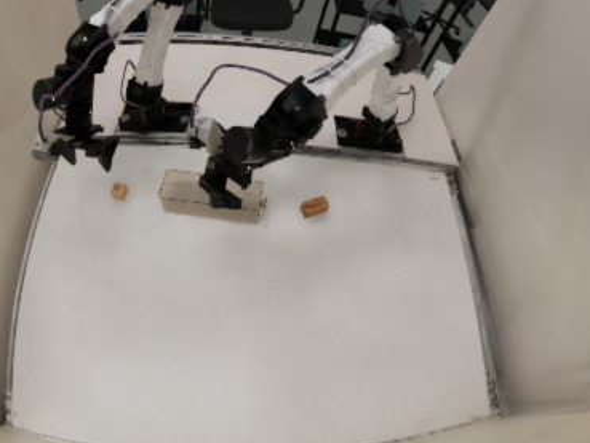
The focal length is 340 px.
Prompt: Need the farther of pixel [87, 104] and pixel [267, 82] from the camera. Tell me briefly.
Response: Pixel [267, 82].

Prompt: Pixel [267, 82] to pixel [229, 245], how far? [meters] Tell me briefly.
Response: Just about 0.543 m.

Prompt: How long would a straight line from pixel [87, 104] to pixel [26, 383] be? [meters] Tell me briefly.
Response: roughly 0.576 m

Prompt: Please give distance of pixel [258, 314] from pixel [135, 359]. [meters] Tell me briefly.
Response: Approximately 0.271 m.

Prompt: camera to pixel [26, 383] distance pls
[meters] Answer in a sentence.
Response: I'd estimate 0.507 m.

